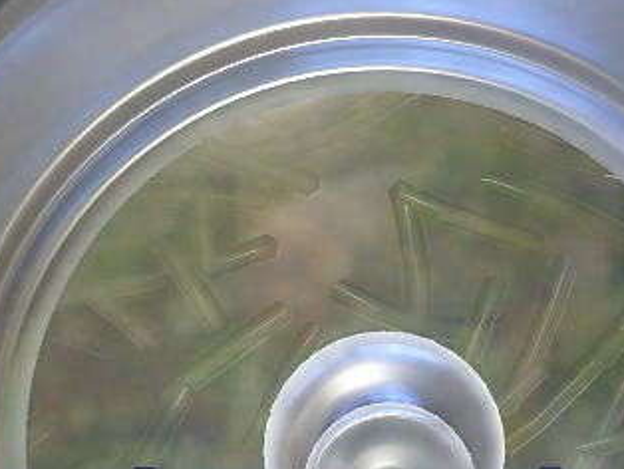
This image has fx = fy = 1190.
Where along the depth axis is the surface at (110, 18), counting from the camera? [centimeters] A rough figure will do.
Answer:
26 centimeters.
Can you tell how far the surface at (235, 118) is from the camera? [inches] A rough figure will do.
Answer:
10 inches.
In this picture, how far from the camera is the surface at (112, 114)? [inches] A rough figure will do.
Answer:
10 inches.
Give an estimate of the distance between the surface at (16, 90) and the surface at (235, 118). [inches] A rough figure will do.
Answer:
2 inches.
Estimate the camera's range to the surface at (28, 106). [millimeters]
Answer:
257 millimeters.
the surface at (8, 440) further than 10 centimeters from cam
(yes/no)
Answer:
Yes.
